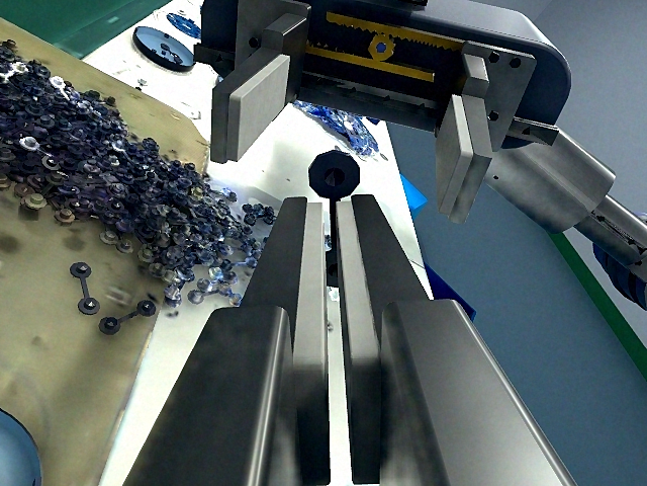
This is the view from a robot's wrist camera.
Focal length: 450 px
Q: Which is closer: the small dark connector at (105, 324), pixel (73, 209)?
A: The small dark connector at (105, 324)
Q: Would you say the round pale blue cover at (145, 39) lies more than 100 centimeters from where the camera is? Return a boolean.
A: False
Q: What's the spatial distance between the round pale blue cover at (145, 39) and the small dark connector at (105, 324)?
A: 37.0 centimeters
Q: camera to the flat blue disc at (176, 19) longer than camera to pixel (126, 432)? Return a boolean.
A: True
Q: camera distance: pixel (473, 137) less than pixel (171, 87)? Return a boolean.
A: True
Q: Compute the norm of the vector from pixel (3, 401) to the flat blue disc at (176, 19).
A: 52.0 centimeters
